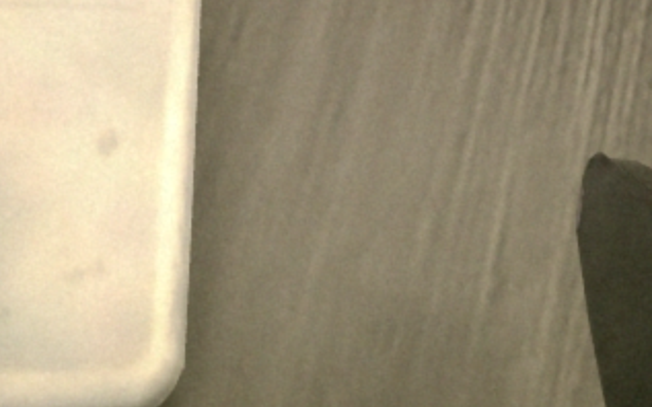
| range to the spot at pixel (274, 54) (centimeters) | 21 |
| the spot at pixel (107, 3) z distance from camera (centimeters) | 19 |
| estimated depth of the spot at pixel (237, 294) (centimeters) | 19 |
